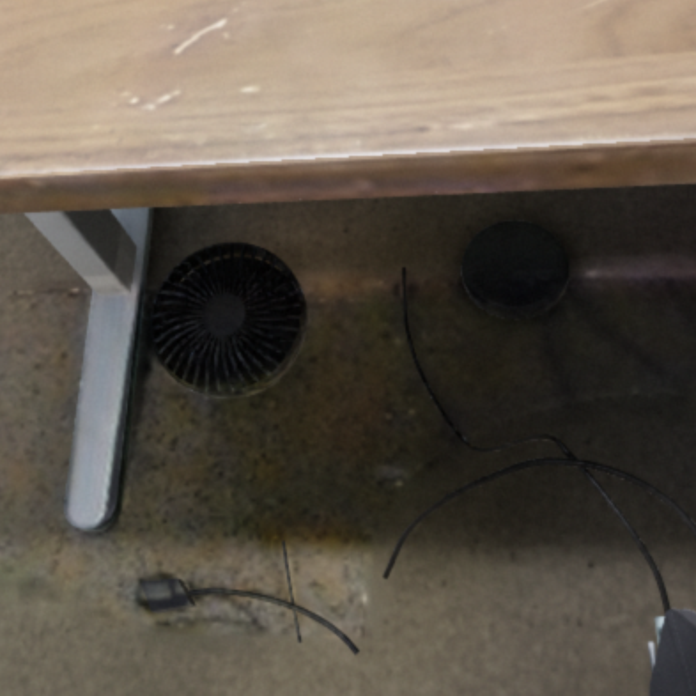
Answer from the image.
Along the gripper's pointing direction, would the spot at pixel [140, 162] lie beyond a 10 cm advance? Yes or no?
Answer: yes
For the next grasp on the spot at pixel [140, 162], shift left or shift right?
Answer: left
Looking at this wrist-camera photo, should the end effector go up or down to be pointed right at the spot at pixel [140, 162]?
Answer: up
